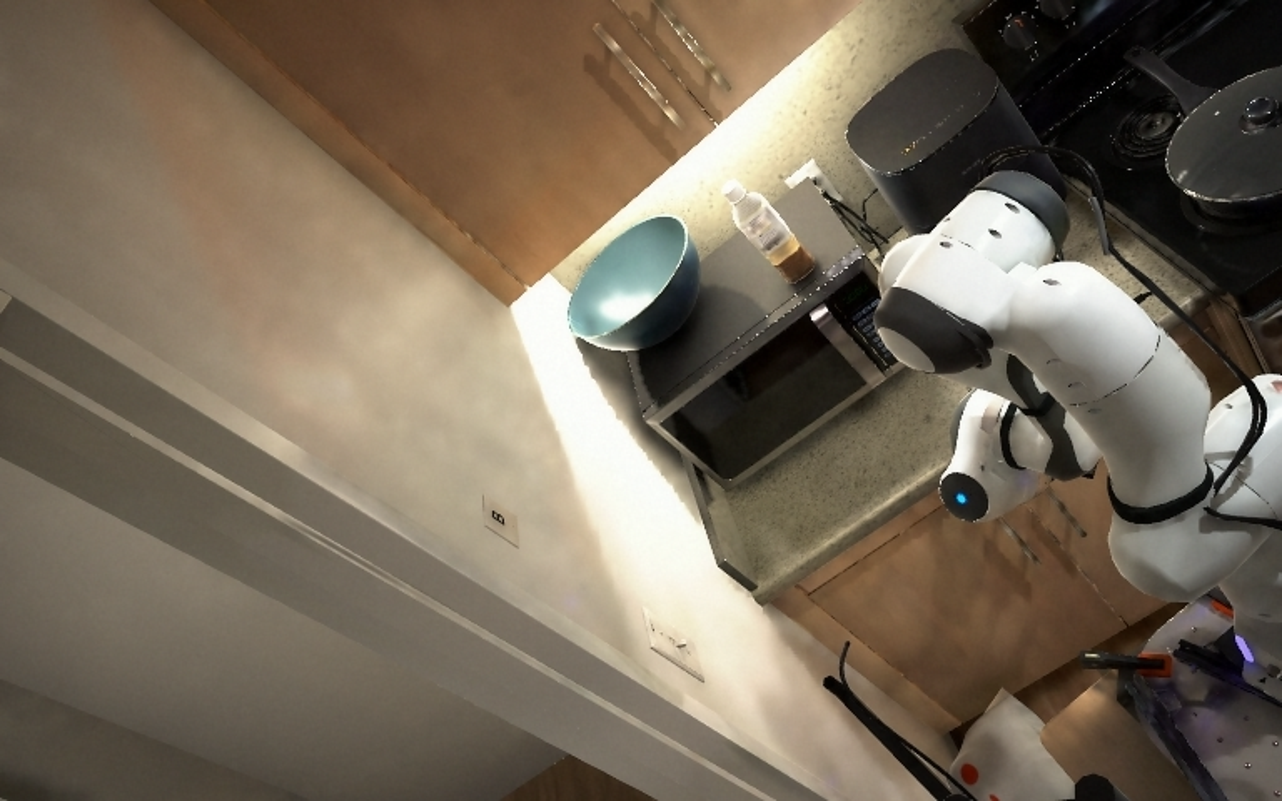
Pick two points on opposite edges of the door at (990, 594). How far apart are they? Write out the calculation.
Actual size ≈ 40.1 cm
Opposite edges: (889, 662), (1061, 548)
Apparent size = √((1061 - 889)² + (662 - 548)²) = 206 px
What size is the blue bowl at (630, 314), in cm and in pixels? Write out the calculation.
Actual size ≈ 26.9 cm
Opposite edges: (587, 341), (692, 237)
Apparent size = √((692 - 587)² + (341 - 237)²) = 148 px
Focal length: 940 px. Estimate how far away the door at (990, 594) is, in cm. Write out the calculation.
Distance = focal length × actual size / apparent size = 940 × 40.1 / 206 = 183.0 cm
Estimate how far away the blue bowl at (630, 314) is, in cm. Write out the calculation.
Distance = focal length × actual size / apparent size = 940 × 26.9 / 148 = 170.9 cm
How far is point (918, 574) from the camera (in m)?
1.752
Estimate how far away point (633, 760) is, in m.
1.200
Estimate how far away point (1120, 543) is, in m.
0.919
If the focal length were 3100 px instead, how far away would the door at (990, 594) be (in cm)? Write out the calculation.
Distance = focal length × actual size / apparent size = 3100 × 40.1 / 206 = 603.4 cm
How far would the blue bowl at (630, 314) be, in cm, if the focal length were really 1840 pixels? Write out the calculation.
Distance = focal length × actual size / apparent size = 1840 × 26.9 / 148 = 334.4 cm
